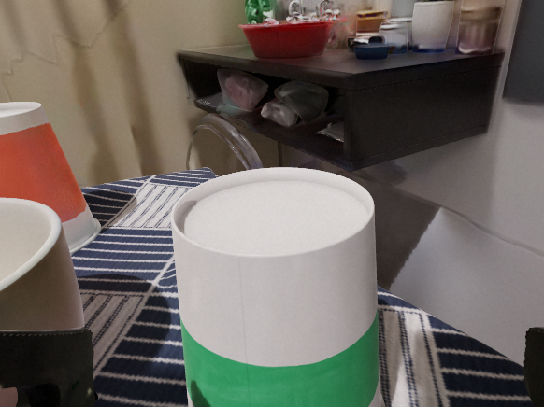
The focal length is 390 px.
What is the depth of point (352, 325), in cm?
10.0
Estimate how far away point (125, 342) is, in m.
0.191
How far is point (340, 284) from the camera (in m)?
0.092
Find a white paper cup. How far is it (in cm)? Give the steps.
Pixel: (242, 232)
Endpoints: (182, 344), (378, 332)
Apparent size = √((378 - 182)² + (344 - 332)²) = 196 px
True size ≈ 5.5 cm
Depth = focal length · true size / apparent size = 390 · 5.5 / 196 = 10.9 cm
